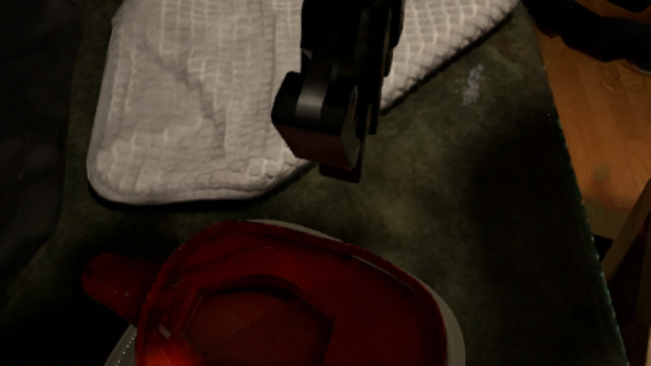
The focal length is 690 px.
Estimate the real-world distance between the point at (534,42) and the point at (54,9). (in centimeters) A rough figure will do.
~45 cm
Estimate the real-world distance between the point at (576,88) and the point at (129,88). (in centimeters) A rough figure will do.
~149 cm
Estimate the real-world distance between the point at (594,62) and the point at (260,210). (in centimeters) A rough figure will do.
~160 cm
What's the camera's distance to the point at (534,42)? (in centimeters) A rough figure will do.
~66 cm
How far away from the viewer does the point at (260,210) sit? (in centimeters) A rough figure will do.
~55 cm
